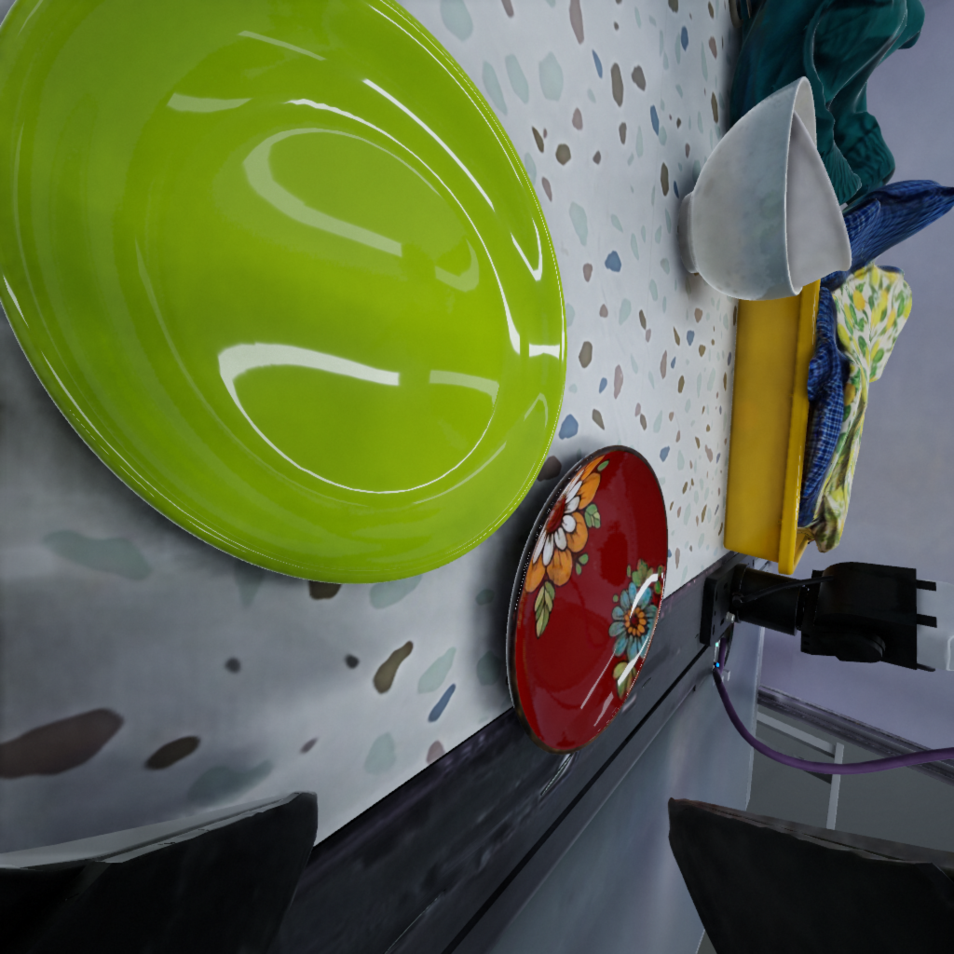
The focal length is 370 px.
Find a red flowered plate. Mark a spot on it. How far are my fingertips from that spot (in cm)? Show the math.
Where the fingertips would meet: at (493, 784), depth ≈ 9.2 cm
Red flowered plate: at (598, 594), depth ≈ 21.6 cm
Ahead = object depth - fingertip depth = 21.6 - 9.2 = 12.4 cm
Right of the fingertips ≈ 6.7 cm
Down from the fingertips ≈ -0.8 cm
Distance = sqrt(ahead^2 + right^2 + down^2) = sqrt(12.4^2 + 6.7^2 + (-0.8)^2) = 14.1 cm
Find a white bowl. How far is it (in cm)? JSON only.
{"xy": [815, 207], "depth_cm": 20.3}
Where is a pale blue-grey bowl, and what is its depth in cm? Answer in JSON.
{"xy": [751, 203], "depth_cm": 21.3}
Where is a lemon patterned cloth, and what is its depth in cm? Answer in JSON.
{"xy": [880, 289], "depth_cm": 41.0}
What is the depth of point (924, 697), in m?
0.54
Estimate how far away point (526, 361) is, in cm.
15.3
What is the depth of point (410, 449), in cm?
12.3
